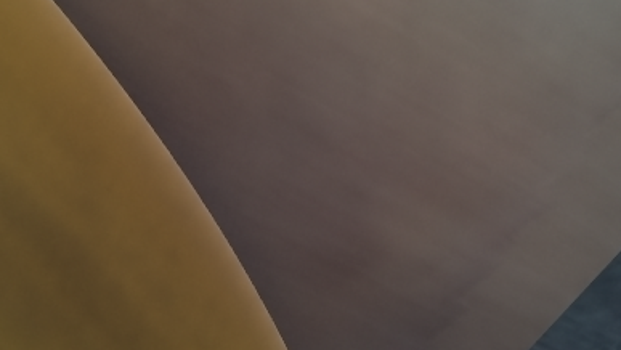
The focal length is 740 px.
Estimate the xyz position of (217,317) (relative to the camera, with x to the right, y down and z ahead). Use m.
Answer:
(-0.006, 0.009, 0.047)

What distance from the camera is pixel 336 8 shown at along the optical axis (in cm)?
6.7

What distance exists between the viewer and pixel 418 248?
7.9 cm

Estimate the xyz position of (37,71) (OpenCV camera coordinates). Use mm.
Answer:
(-15, -6, 40)

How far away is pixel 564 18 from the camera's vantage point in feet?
0.226

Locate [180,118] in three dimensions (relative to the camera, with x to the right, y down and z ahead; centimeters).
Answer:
(-1.2, -0.5, 7.1)

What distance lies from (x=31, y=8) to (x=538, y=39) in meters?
0.046

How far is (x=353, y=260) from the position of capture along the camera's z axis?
79 millimetres

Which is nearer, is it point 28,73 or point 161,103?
point 28,73

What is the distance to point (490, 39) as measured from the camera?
0.069m

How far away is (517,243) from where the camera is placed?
8.0 cm

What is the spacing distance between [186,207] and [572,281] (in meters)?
0.050

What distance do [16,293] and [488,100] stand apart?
50mm

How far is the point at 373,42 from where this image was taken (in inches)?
2.70

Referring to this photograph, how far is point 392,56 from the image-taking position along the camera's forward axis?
6.9 cm

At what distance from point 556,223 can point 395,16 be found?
0.093ft

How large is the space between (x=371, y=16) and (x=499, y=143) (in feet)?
0.061

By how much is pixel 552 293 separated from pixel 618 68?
0.026 meters

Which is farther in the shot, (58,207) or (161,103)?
(161,103)

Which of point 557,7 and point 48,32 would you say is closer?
point 48,32

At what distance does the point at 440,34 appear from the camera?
6.9 cm
